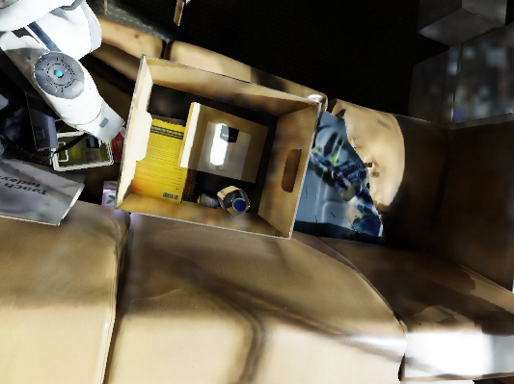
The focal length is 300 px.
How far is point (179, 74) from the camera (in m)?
0.665
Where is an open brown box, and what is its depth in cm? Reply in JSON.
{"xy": [276, 185], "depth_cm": 82.0}
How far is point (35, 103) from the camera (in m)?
0.603
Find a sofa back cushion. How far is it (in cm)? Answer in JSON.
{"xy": [493, 335], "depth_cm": 70.2}
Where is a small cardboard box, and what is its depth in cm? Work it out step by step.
Pixel: (229, 146)
Edge pixels: (215, 174), (230, 114)
Size in the image = √((230 - 215)² + (174 - 114)²) = 62 px
Physical size ≈ 15.8 cm
Distance = focal length · physical size / size in the image = 300 · 15.8 / 62 = 76.5 cm
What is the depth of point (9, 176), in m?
0.642
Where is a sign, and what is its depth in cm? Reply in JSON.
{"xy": [24, 193], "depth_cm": 59.3}
